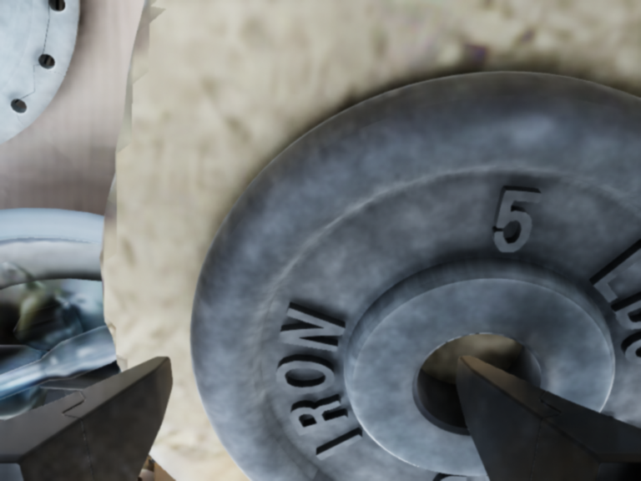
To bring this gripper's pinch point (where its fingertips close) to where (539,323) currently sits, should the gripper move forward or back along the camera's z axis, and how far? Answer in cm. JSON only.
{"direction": "back", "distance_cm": 2.1}

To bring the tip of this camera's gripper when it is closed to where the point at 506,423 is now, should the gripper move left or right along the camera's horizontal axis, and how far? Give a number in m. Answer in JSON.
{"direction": "right", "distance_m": 0.046}

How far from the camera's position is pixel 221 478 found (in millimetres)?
220

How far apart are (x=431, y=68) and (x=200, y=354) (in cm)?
10.0

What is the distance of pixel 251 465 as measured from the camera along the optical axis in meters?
0.186

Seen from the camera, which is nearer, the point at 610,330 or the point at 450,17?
the point at 450,17

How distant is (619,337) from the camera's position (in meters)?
0.166

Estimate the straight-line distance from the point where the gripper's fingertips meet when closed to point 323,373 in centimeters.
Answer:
0.3

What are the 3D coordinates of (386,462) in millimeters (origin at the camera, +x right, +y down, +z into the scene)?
(22, 73, 193)

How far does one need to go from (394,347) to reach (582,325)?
50 mm

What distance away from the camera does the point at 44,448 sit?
109 millimetres

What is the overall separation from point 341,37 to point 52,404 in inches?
4.31

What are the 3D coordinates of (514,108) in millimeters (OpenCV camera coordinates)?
(43, -30, 131)

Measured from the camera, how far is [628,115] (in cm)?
13.2

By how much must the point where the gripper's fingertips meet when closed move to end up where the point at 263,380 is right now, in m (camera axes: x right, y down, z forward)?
(-0.016, 0.004, 0.001)

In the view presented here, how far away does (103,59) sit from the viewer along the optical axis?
37.6 centimetres

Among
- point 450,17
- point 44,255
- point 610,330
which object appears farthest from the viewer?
point 44,255

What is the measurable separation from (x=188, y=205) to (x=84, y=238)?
0.655ft

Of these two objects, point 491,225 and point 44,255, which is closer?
point 491,225

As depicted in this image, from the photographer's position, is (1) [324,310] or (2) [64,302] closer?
(1) [324,310]

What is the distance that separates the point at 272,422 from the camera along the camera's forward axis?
18.4cm

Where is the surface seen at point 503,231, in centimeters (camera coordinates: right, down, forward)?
(4.8, -0.2, 15.2)

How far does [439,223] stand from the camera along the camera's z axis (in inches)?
5.99

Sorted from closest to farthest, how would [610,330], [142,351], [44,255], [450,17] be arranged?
[450,17], [610,330], [142,351], [44,255]

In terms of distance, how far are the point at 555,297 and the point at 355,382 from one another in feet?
0.194

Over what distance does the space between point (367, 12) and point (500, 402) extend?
0.327 ft

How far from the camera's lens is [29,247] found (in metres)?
0.396
